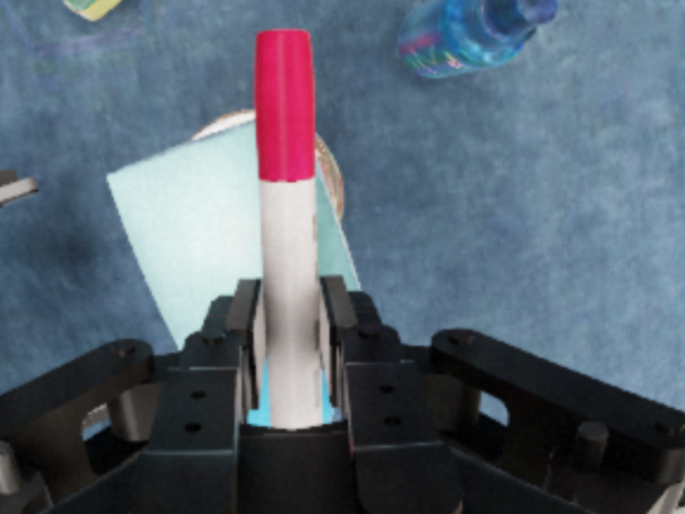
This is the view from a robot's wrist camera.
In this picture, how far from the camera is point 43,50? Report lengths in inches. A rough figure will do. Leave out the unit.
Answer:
11
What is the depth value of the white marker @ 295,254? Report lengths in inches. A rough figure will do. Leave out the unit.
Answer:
6
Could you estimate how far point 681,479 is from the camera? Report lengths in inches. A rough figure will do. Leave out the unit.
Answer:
3
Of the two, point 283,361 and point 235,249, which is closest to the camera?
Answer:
point 283,361
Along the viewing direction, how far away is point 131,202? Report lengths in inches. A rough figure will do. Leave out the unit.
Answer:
7
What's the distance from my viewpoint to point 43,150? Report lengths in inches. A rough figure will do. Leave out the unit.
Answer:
12
